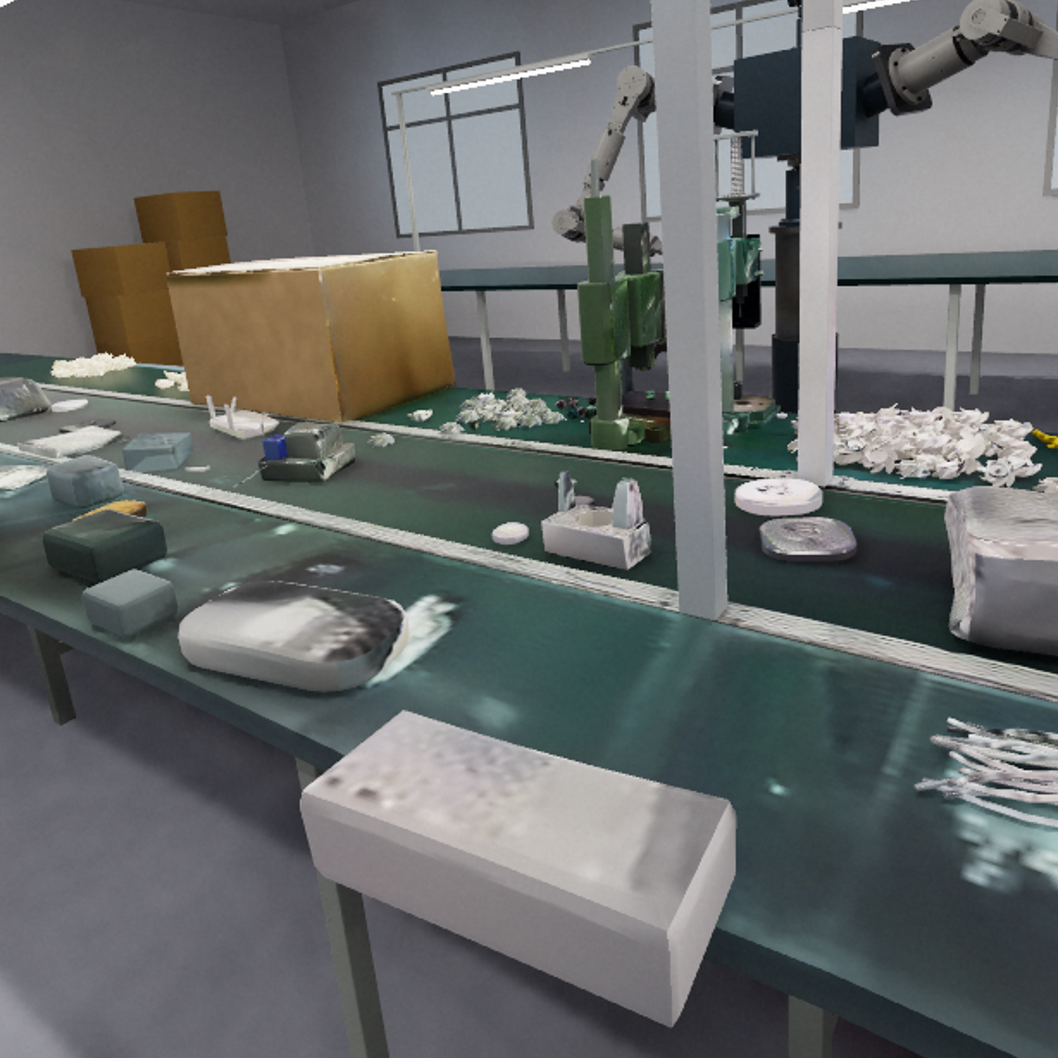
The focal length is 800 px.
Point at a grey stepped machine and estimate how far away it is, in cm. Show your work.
Pixel: (314, 459)
Opposite edges: (264, 452), (354, 452)
Size in pixels = 354 - 264 = 90 px
True size ≈ 16.0 cm
Distance from the camera = focal length · true size / size in pixels = 800 · 16.0 / 90 = 142.2 cm
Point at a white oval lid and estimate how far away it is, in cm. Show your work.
Pixel: (796, 493)
Opposite edges: (734, 497), (821, 497)
Size in pixels = 821 - 734 = 87 px
True size ≈ 11.8 cm
Distance from the camera = focal length · true size / size in pixels = 800 · 11.8 / 87 = 108.5 cm
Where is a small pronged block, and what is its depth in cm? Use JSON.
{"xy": [616, 545], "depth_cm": 97.4}
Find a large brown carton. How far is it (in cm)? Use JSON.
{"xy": [269, 348], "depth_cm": 186.4}
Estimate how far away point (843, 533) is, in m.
0.999
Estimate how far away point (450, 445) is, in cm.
157.0
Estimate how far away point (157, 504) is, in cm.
135.8
